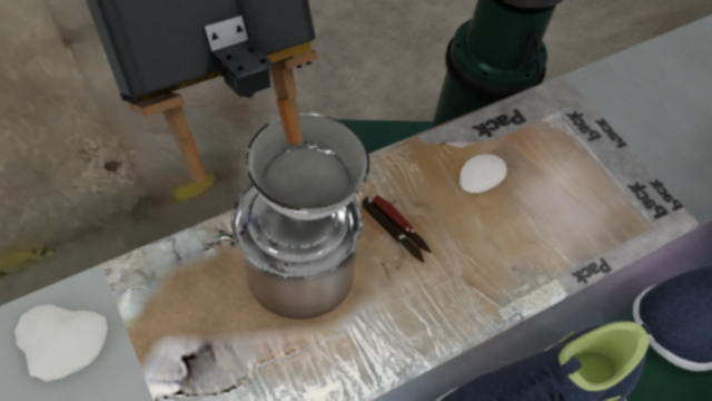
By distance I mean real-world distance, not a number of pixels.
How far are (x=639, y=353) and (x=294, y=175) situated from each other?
1.205ft

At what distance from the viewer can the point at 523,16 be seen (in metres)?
0.909

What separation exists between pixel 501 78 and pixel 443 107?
13.1cm

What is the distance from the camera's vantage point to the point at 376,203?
0.838 m

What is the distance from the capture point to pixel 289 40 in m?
0.503

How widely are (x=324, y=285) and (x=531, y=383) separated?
21.4 centimetres

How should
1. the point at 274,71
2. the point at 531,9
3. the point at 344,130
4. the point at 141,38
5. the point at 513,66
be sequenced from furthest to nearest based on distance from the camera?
the point at 513,66 → the point at 531,9 → the point at 344,130 → the point at 274,71 → the point at 141,38

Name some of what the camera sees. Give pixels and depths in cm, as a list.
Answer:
- white rounded blob [57,348]: 68.7 cm
- silver metal container [273,215]: 68.3 cm
- thread snips [383,216]: 83.2 cm

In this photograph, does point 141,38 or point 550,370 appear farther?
point 550,370

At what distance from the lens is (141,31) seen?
447mm

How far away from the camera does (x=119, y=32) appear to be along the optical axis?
17.40 inches

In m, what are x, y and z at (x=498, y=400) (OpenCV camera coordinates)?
(0.133, 0.186, 0.669)

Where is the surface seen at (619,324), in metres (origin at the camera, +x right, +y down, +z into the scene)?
(0.255, 0.120, 0.697)

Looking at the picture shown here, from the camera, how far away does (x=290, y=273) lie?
669mm

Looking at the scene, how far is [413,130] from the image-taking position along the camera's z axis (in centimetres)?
151.1

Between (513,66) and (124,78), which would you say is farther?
(513,66)

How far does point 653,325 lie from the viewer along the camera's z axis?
77.1 centimetres

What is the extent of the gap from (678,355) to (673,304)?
54 millimetres
